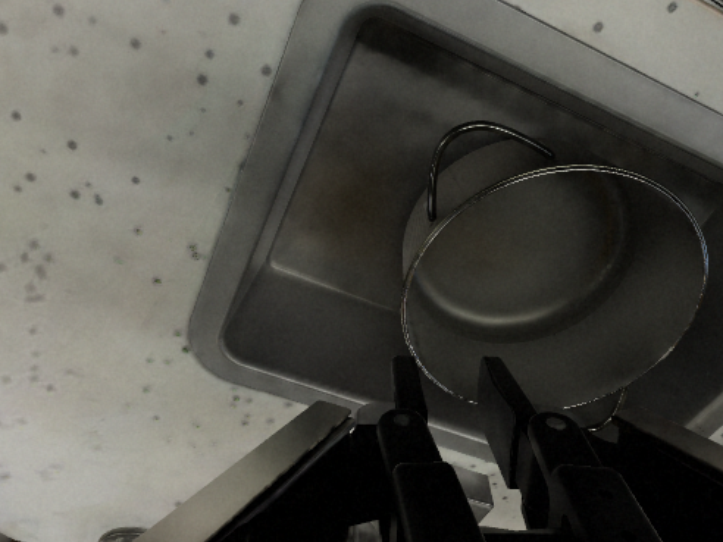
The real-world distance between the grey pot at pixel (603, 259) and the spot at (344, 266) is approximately 0.142 metres.
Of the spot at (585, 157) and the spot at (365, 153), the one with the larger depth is the spot at (365, 153).
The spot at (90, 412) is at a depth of 0.243 metres.
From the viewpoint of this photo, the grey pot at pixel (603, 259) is 0.274 metres away.
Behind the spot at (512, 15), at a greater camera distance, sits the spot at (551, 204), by 0.108 metres.
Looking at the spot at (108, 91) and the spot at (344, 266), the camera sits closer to the spot at (108, 91).
